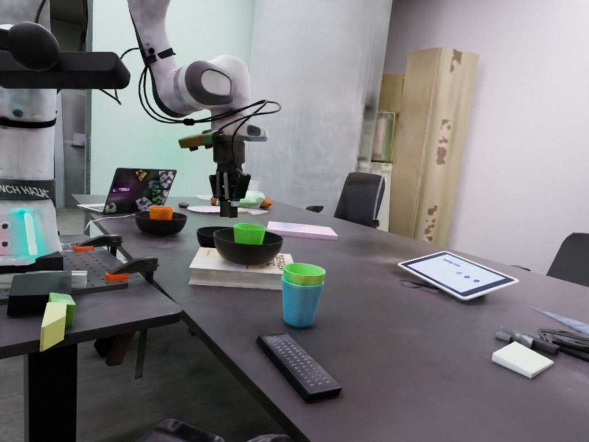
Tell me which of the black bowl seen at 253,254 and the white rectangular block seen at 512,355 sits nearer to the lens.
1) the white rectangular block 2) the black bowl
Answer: 1
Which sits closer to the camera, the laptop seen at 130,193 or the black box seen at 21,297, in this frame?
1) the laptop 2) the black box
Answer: 2
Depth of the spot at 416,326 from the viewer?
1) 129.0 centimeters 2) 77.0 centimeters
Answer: 2
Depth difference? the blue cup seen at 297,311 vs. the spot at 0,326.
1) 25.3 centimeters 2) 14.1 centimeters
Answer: 2
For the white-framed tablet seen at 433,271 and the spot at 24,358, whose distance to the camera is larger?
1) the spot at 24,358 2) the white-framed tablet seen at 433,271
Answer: 2
